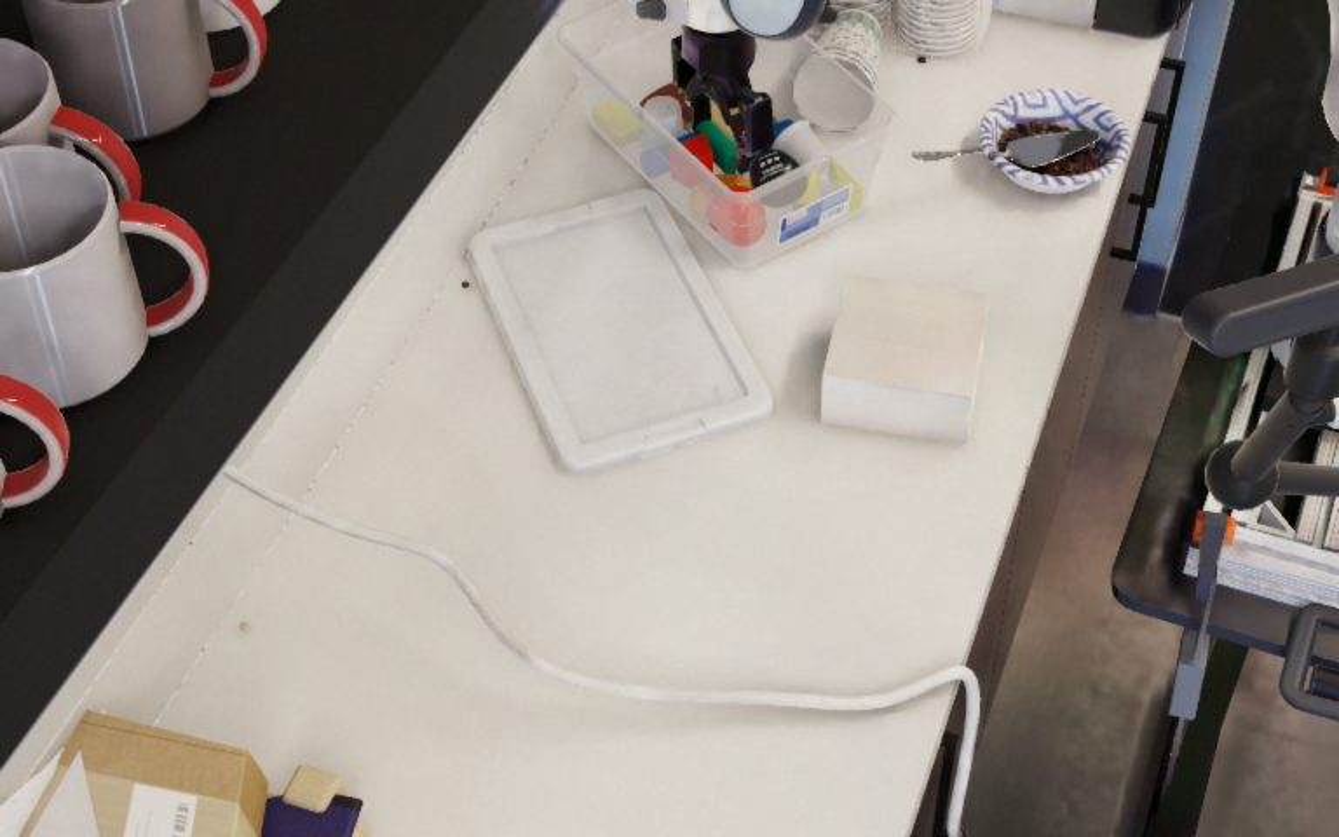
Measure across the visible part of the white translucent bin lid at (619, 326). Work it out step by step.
Physical size ≈ 20.8 cm
Endpoints: (518, 371), (711, 286)
Apparent size = √((711 − 518)² + (371 − 286)²) = 211 px
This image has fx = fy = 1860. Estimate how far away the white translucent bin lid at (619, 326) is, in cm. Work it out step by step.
Distance = focal length × physical size ÷ apparent size = 1860 × 20.8 ÷ 211 = 183.4 cm
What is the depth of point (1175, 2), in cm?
201.9
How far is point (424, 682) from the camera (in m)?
1.508
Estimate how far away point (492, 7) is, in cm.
101.4
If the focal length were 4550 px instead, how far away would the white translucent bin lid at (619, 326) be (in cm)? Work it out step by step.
Distance = focal length × physical size ÷ apparent size = 4550 × 20.8 ÷ 211 = 448.5 cm
